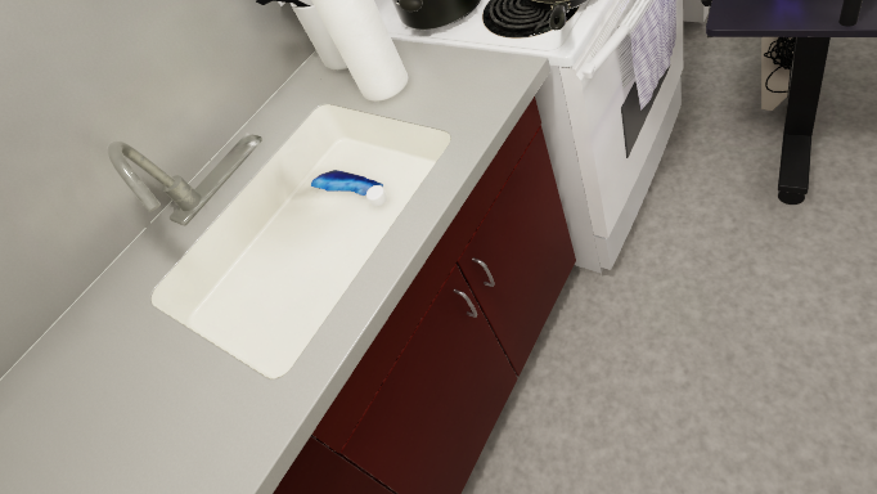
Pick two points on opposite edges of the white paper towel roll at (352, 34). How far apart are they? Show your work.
Real size ≈ 10.8 cm
Opposite edges: (335, 43), (383, 20)
Size in pixels = √((383 - 335)² + (43 - 20)²) = 53 px
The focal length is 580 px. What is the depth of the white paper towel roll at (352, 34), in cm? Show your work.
Distance = focal length × real size / size in pixels = 580 × 10.8 / 53 = 118.2 cm
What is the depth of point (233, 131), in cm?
136.5
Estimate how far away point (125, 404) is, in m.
0.95
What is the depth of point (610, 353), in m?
1.69
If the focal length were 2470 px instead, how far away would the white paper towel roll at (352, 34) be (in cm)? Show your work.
Distance = focal length × real size / size in pixels = 2470 × 10.8 / 53 = 503.3 cm
